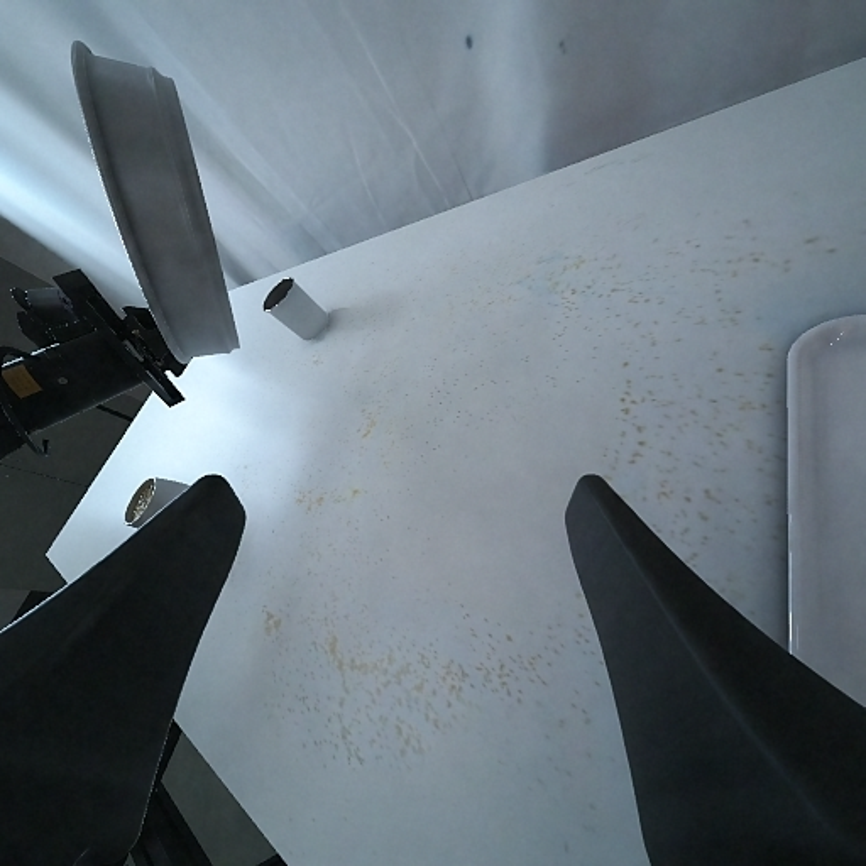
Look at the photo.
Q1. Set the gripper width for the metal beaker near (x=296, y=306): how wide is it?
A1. 61mm

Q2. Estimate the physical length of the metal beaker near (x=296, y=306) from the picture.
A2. 104mm

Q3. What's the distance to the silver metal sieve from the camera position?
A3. 212mm

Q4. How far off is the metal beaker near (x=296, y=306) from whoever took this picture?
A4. 540mm

